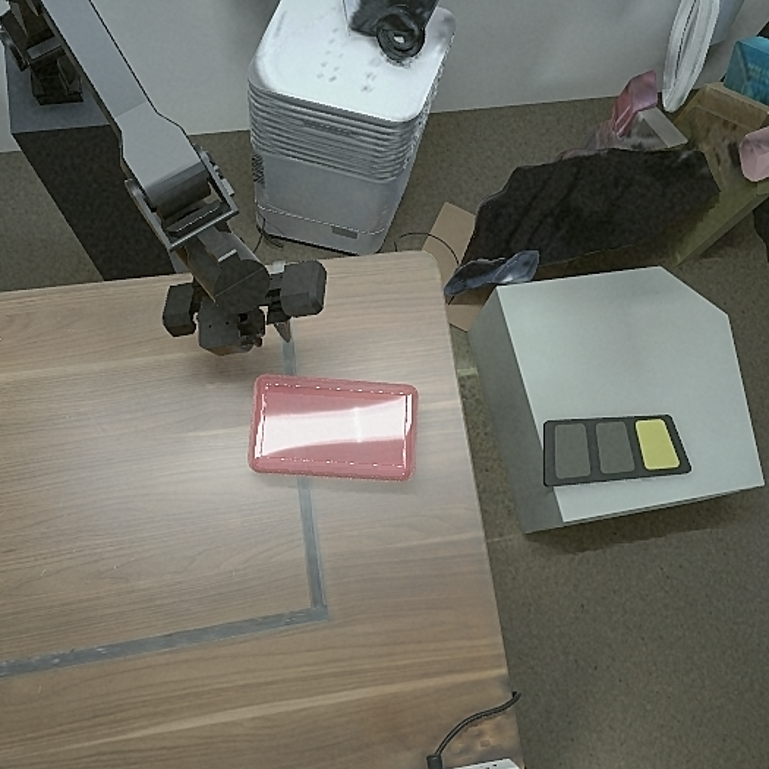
What distance is the dark grey rectangular panel from the camera at? (Unit: cm) Format: JSON
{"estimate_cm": 162}

Looking at the picture, what's the actual width of the translucent pink container? (Unit: cm) Format: JSON
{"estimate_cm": 12}

Compute the real length of the dark grey rectangular panel. (Unit: cm) Format: JSON
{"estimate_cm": 30}

Estimate the dark grey rectangular panel's real width, not how big it looks in the image. (Unit: cm) Format: JSON
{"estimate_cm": 13}

What's the end-to-end length of the translucent pink container? (Unit: cm) Format: JSON
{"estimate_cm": 20}

From this photo, how wide is the white box at pixel column 536, row 358? (Unit: cm) Format: JSON
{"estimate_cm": 55}

